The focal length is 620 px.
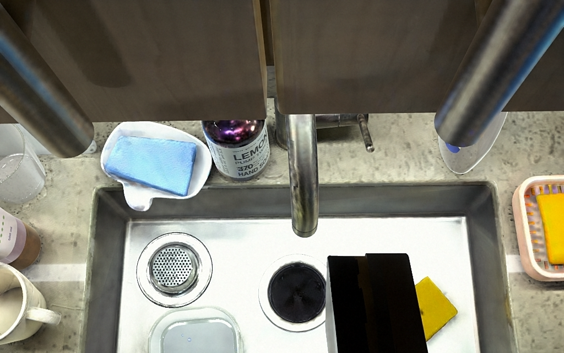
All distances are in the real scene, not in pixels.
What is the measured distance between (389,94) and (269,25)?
41 mm

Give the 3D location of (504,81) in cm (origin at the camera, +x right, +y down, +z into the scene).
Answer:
(4.0, -1.7, 11.3)

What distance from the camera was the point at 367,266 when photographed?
0.105 m

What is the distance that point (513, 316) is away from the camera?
752 mm

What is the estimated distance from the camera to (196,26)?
150 millimetres

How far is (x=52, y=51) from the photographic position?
0.160 m

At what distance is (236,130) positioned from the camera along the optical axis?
2.255 ft

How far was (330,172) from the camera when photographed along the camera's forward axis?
32.19 inches

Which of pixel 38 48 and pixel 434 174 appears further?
pixel 434 174

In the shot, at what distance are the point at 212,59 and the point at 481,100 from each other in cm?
7.4

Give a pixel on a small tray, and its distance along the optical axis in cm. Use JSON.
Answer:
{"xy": [520, 198], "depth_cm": 75.9}

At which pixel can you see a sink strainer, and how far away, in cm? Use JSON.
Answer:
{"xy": [178, 278], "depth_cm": 91.3}

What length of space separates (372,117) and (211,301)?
1.174ft

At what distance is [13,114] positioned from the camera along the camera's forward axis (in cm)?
12.2

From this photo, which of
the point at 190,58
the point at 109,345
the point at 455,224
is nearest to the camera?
the point at 190,58

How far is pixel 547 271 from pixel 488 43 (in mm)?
708

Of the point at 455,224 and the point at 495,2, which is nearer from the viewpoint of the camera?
the point at 495,2

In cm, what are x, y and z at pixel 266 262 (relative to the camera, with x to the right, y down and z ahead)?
(-2.4, 13.1, 94.3)

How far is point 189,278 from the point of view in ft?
2.998

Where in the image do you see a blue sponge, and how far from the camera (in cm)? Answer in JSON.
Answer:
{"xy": [136, 153], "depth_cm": 79.7}
